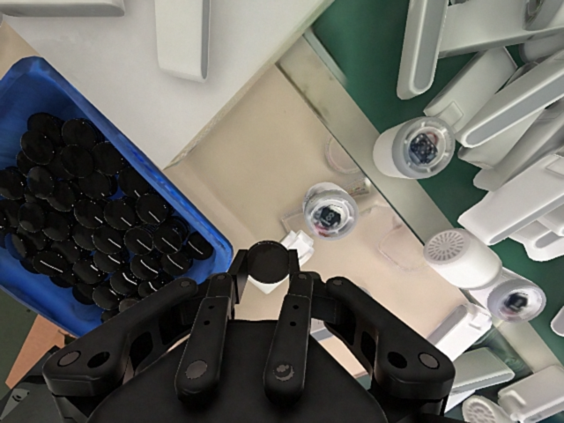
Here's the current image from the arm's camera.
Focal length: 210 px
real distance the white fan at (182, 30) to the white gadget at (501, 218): 13.5 in
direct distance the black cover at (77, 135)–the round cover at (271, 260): 10.2 in
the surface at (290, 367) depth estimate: 2.5 in
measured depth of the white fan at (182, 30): 6.8 in
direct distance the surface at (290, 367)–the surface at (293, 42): 10.8 in
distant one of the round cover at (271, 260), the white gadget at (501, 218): the white gadget
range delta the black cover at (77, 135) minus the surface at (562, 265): -2.5 in
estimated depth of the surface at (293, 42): 8.6 in
